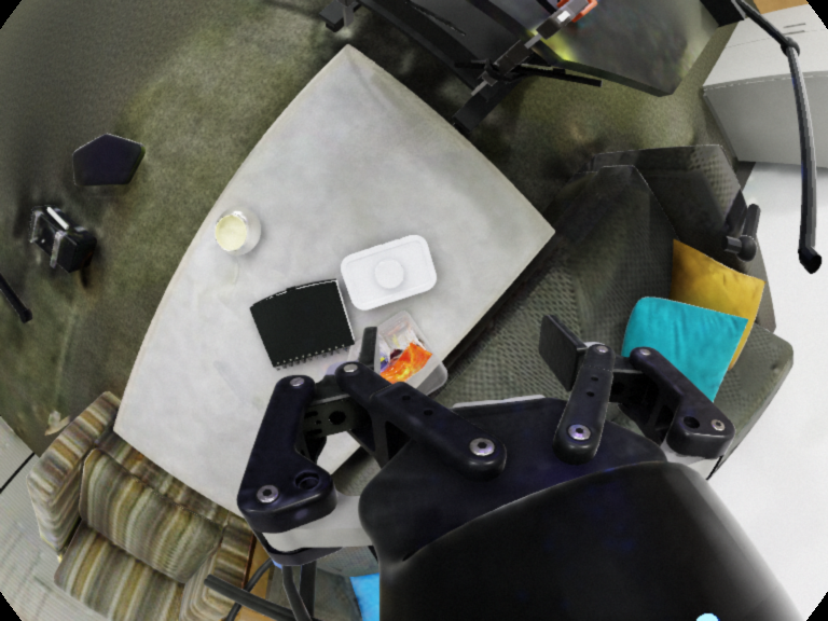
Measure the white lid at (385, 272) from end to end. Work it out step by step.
Physical size ≈ 15.8 cm
Edges: (346, 286), (431, 258)
Apparent size = √((431 - 346)² + (286 - 258)²) = 89 px
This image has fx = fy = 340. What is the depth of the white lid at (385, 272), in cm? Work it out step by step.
Depth = focal length × physical size / apparent size = 340 × 15.8 / 89 = 60.4 cm
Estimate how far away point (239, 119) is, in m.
0.87
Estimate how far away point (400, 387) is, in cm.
9.8
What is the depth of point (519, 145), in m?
1.01
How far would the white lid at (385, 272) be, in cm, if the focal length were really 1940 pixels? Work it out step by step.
Depth = focal length × physical size / apparent size = 1940 × 15.8 / 89 = 344.4 cm
